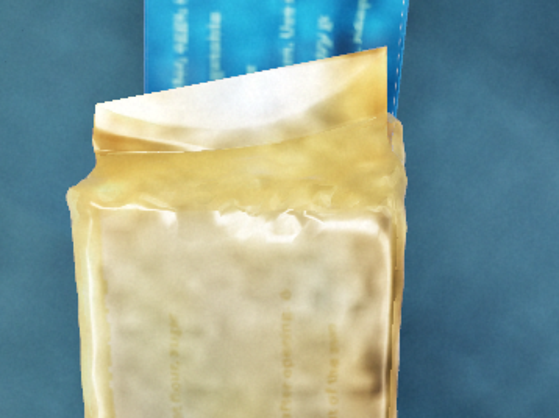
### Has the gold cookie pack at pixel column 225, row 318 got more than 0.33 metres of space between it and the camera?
no

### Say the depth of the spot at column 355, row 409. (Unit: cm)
16.9

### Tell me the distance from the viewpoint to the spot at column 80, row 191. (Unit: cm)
16.4

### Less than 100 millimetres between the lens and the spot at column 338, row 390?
no

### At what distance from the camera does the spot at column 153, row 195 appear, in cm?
16.2

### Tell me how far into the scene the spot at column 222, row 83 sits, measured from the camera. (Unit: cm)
17.7

